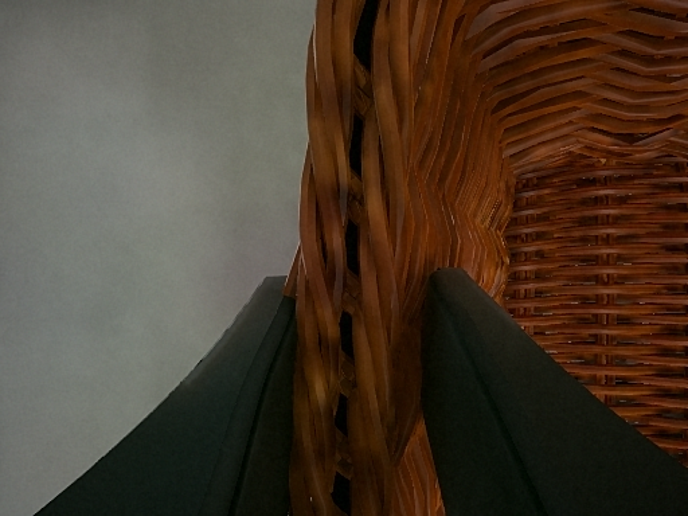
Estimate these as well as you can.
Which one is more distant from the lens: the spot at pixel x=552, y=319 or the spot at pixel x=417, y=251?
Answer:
the spot at pixel x=552, y=319
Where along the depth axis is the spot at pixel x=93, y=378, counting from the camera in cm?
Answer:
18.1 centimetres
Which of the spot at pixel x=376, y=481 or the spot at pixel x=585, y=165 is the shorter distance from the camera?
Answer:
the spot at pixel x=376, y=481
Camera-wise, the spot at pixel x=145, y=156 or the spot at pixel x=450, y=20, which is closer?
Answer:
the spot at pixel x=450, y=20
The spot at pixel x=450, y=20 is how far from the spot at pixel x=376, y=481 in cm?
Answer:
7.0 centimetres
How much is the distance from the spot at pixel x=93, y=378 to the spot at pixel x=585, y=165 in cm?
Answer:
17.6 centimetres
